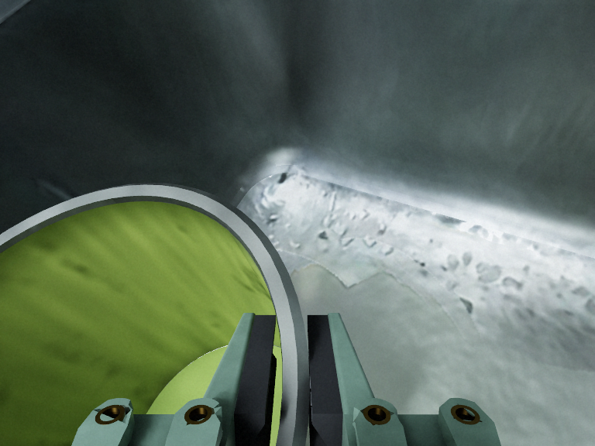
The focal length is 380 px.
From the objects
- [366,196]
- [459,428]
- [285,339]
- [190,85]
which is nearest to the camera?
[459,428]

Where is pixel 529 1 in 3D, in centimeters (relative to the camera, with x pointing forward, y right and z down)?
(21.0, 12.7, -12.1)

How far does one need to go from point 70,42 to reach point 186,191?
185mm

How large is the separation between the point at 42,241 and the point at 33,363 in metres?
0.077

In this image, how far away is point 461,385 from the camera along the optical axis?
1.002 ft

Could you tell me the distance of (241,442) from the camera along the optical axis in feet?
0.312

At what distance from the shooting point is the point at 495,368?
0.304 meters

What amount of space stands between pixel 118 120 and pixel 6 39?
0.286 feet

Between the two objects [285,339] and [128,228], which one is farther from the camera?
[128,228]

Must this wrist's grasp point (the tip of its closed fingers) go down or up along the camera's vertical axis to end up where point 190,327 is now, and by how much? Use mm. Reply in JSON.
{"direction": "down", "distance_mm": 33}

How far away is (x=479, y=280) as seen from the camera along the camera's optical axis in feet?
1.108

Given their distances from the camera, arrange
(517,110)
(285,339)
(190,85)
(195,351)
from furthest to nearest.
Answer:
1. (190,85)
2. (195,351)
3. (517,110)
4. (285,339)

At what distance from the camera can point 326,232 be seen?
1.332ft

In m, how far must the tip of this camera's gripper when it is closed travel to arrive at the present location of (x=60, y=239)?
0.134

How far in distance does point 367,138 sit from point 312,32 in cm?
11.0

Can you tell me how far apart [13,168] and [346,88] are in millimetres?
256

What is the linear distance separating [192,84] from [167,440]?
0.336 meters

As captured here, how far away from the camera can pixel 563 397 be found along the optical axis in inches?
11.14

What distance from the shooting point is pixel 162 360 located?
0.963 feet

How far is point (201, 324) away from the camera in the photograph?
285mm

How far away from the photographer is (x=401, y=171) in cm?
37.5

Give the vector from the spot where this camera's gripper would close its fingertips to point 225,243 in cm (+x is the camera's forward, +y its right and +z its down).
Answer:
(3.7, -3.1, -3.5)

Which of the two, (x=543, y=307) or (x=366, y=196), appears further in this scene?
(x=366, y=196)

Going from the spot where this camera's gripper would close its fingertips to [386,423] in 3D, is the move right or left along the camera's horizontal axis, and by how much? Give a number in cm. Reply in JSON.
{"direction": "right", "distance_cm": 2.1}

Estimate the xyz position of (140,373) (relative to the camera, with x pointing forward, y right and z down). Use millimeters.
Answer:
(284, -116, 111)

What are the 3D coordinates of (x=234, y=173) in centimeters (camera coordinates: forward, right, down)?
(44.2, -7.3, -5.7)
